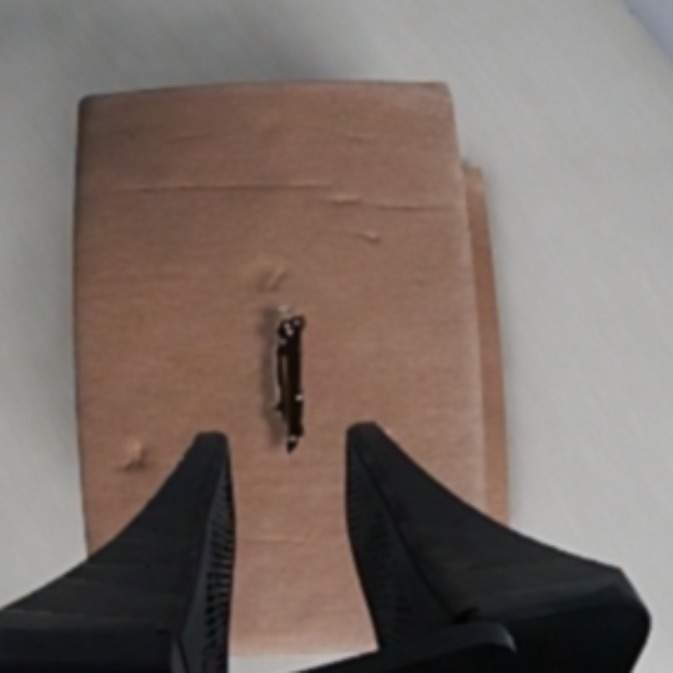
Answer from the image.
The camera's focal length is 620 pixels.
Relative to the camera, the spot at (547, 151) sits at a depth of 321 millimetres.
The spot at (403, 194) sits deeper in the scene than the spot at (361, 554), by 91 millimetres.
With the spot at (412, 351) set to zero depth, the spot at (295, 344) sits at 98 millimetres.
The scene depth at the spot at (43, 241) is 293 millimetres.
The 3D distance between the spot at (403, 194) and the spot at (295, 344) comes to 113 millimetres.
The photo places the spot at (603, 1) at a depth of 338 millimetres.
